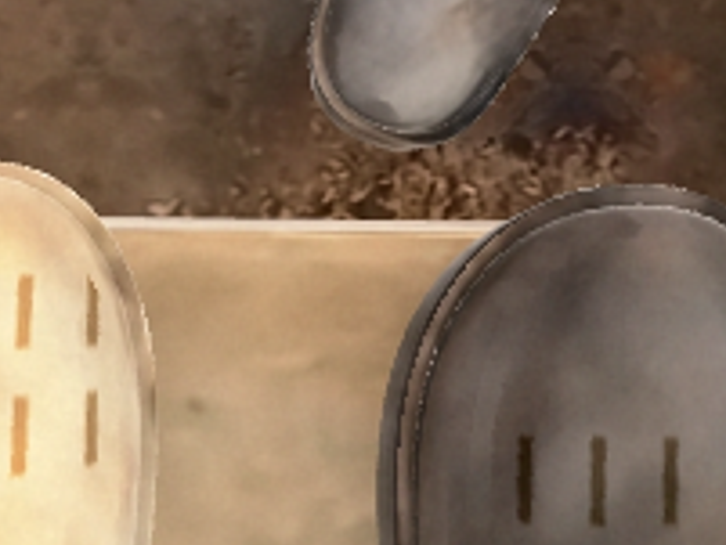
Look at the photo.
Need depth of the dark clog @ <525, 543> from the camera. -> 200 mm.
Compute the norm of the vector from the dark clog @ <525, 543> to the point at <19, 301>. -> 135 mm.
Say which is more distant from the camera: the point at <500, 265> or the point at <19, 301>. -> The point at <500, 265>.
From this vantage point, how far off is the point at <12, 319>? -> 152 mm.
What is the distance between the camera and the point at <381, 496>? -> 231 mm.
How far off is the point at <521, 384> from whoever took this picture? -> 207 mm.
